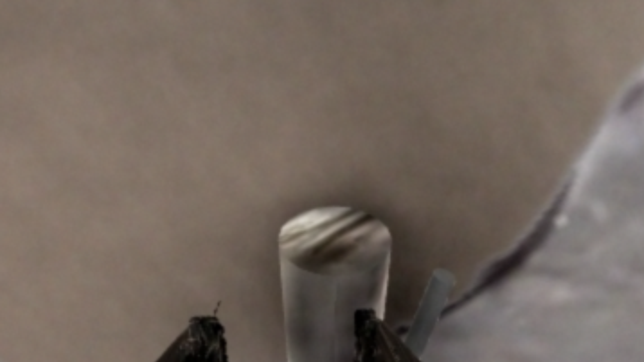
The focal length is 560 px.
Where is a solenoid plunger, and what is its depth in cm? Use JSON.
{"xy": [333, 253], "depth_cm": 9.4}
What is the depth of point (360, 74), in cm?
9.6
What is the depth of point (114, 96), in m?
0.095
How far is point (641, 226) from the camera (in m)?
0.112
